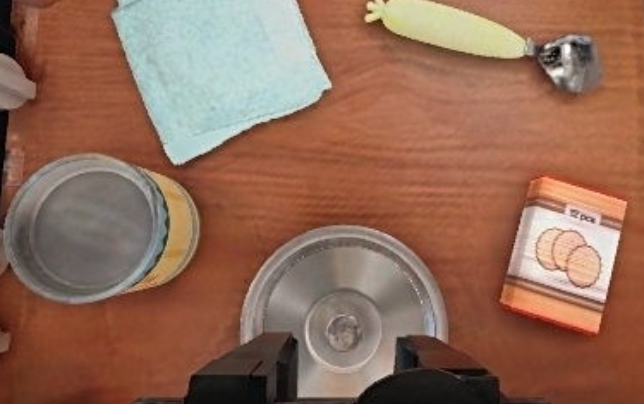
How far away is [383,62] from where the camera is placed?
0.763 ft

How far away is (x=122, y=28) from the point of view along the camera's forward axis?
0.239 meters

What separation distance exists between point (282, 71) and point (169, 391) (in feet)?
0.629

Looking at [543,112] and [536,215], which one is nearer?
[536,215]

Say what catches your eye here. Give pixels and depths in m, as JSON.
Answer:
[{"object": "yellow green handled utensil", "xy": [452, 26], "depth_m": 0.211}, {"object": "stove knob", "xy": [14, 88], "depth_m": 0.228}, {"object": "light teal cloth", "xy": [201, 88], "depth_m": 0.233}]

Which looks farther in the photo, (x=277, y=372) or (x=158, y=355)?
(x=158, y=355)

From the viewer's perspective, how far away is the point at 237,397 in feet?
0.280

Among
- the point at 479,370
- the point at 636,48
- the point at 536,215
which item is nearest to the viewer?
the point at 479,370

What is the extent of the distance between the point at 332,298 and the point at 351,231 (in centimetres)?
3.4

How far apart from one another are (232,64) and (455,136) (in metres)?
0.140

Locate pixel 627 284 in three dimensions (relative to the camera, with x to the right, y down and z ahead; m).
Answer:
(0.175, 0.047, 0.209)

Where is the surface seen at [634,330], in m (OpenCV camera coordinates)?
(0.177, 0.073, 0.206)

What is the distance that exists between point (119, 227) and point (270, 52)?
12.7cm

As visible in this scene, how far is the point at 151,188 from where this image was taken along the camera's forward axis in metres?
0.181

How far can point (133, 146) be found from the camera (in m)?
0.238

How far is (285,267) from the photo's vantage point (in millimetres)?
195

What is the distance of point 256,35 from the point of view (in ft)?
0.767

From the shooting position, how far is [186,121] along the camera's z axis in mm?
230
